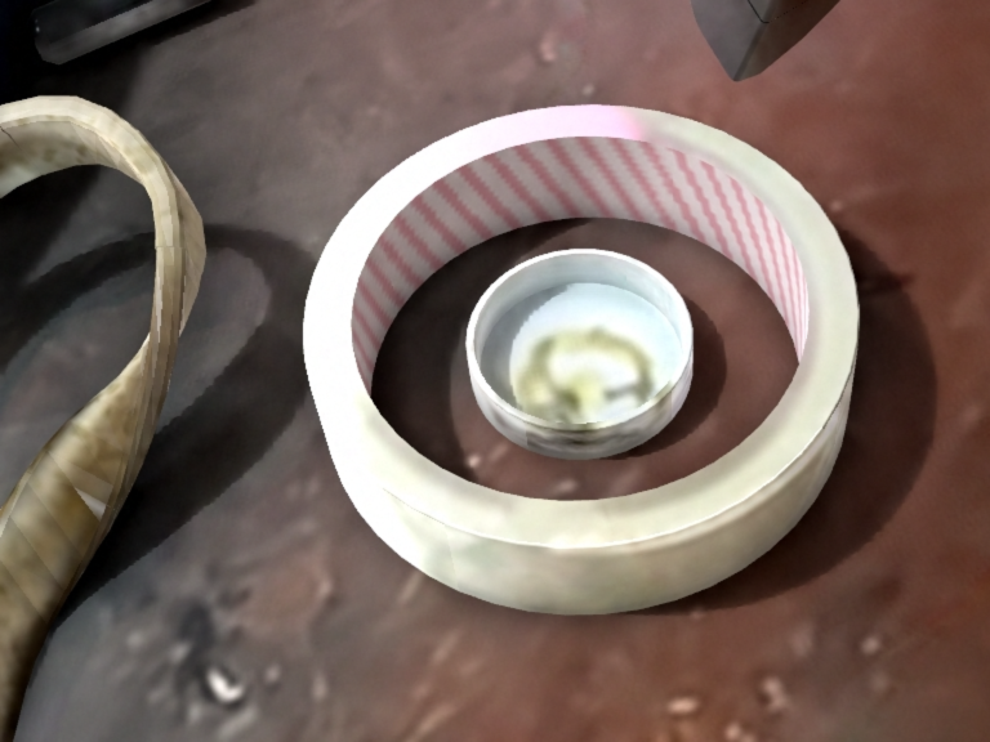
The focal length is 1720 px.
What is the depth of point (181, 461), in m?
0.306
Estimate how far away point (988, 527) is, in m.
0.284
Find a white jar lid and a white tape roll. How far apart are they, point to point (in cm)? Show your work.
White jar lid: pixel (582, 313), depth ≈ 31.6 cm
White tape roll: pixel (365, 286), depth ≈ 30.2 cm
Difference across the image ≈ 3.9 cm
Depth difference = 31.6 − 30.2 = 1.4 cm
Distance = √(difference across the image² + depth difference²) = √(3.9² + 1.4²) = 4.1 cm
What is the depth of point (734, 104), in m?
0.344
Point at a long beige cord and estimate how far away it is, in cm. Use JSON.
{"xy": [67, 528], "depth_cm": 28.8}
